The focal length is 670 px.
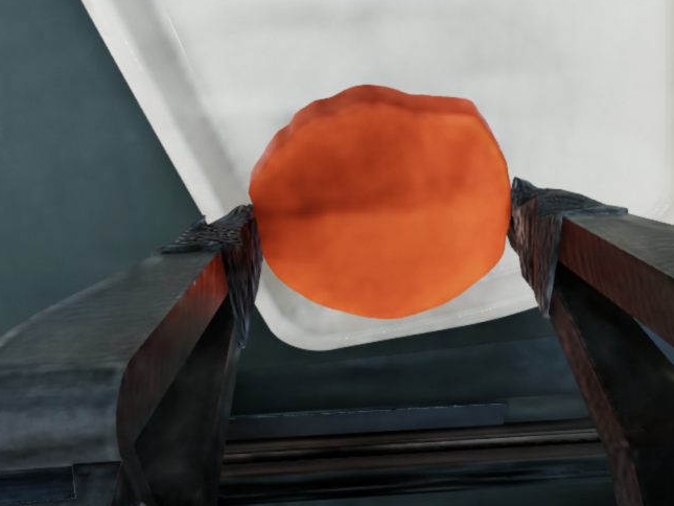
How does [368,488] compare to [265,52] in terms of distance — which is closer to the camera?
[265,52]

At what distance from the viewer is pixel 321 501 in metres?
0.320

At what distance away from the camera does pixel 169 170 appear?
0.672 ft

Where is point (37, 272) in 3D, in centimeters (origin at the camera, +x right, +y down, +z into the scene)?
(-9.9, 0.6, 22.8)

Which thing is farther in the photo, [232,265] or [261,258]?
[261,258]

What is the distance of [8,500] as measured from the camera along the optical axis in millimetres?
73

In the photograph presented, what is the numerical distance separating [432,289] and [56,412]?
96 millimetres

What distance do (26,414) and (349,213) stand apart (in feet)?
0.261

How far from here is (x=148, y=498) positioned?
84mm

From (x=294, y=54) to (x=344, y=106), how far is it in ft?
0.197

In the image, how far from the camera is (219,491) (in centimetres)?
28.4

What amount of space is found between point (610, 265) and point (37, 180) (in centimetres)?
16.9

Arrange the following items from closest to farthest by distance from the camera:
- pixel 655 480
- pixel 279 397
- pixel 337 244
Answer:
pixel 655 480 < pixel 337 244 < pixel 279 397

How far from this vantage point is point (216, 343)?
126 mm

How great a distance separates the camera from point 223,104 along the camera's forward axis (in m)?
0.189

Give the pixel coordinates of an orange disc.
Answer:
(401, 232)

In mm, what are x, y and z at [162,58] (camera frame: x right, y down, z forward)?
(-45, -50, 176)

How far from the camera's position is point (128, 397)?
78 millimetres
